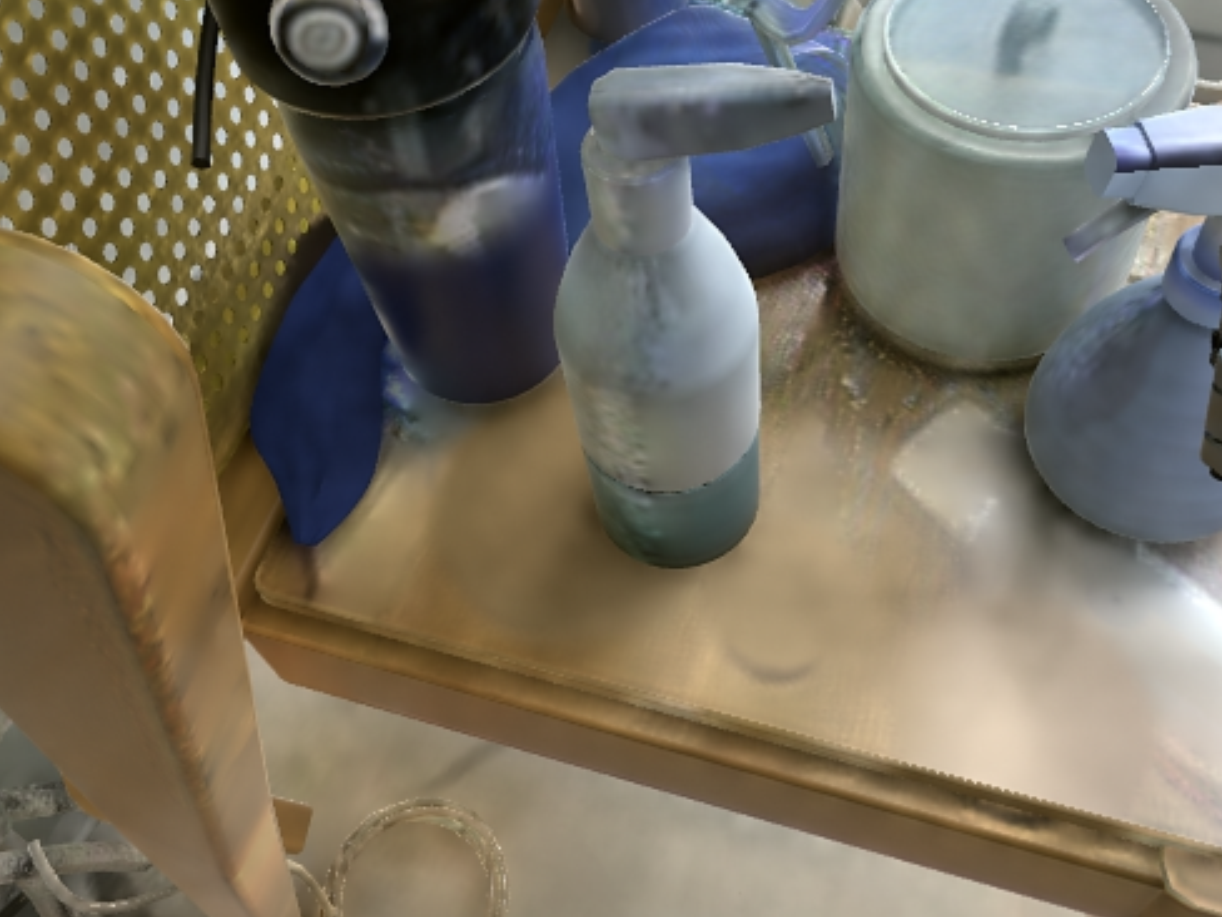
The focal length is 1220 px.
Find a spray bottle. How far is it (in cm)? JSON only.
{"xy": [687, 359], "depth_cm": 36.7}
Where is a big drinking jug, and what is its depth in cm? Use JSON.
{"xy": [426, 51], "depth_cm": 34.7}
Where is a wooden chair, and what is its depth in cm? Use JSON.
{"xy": [63, 572], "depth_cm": 16.9}
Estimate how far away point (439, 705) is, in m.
0.488
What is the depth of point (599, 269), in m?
0.357
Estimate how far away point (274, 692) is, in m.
0.857
